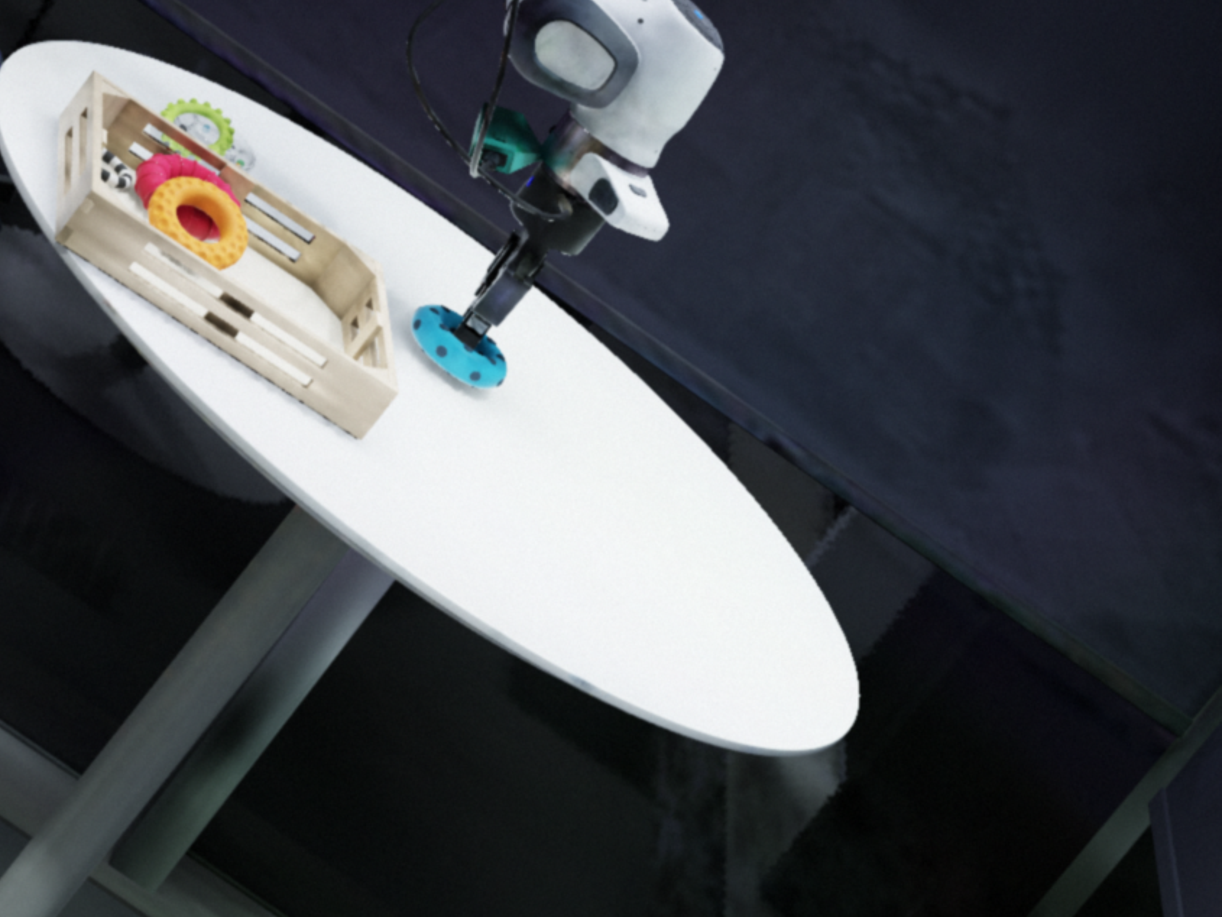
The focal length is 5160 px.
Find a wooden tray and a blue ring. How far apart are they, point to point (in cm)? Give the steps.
Wooden tray: pixel (253, 313), depth: about 410.7 cm
Blue ring: pixel (488, 357), depth: about 443.9 cm
Gap across the image: about 19.0 cm
Depth gap = 443.9 - 410.7 = 33.2 cm
Straight-line distance = sqrt(gap across the image^2 + depth gap^2) = sqrt(19.0^2 + 33.2^2) = 38.3 cm
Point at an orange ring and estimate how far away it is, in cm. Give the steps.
Pixel: (195, 193)
Edge pixels: (157, 188), (246, 247)
Span in pixels = sqrt((246 - 157)^2 + (247 - 188)^2) = 107 px
Physical span: about 8.7 cm
Distance = focal length * physical span / span in pixels = 5160 * 8.7 / 107 = 419.6 cm
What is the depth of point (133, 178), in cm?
431.6
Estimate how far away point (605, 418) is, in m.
4.65
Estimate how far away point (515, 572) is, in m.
4.14
